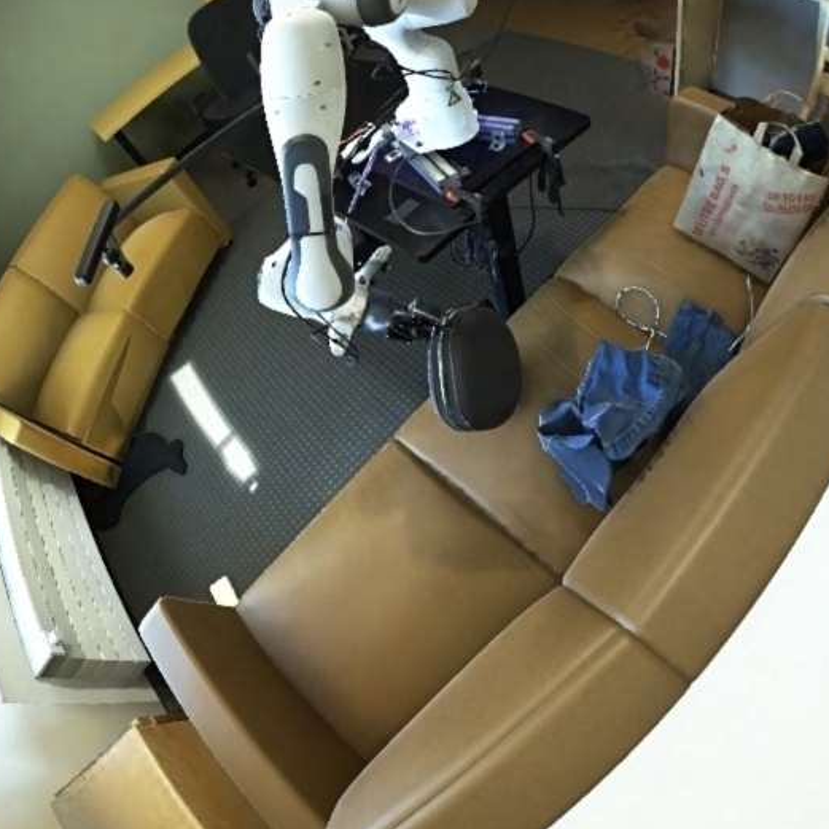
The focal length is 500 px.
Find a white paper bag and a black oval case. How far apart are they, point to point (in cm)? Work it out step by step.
White paper bag: pixel (737, 220), depth: about 97.0 cm
Black oval case: pixel (486, 389), depth: about 91.4 cm
Gap across the image: about 72.7 cm
Depth gap = 97.0 - 91.4 = 5.6 cm
Distance = sqrt(gap across the image^2 + depth gap^2) = sqrt(72.7^2 + 5.6^2) = 72.9 cm
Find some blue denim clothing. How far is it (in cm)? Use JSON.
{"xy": [642, 381], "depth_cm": 88.6}
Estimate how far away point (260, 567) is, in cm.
157.2
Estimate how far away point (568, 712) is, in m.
0.492
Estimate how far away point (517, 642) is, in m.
0.668
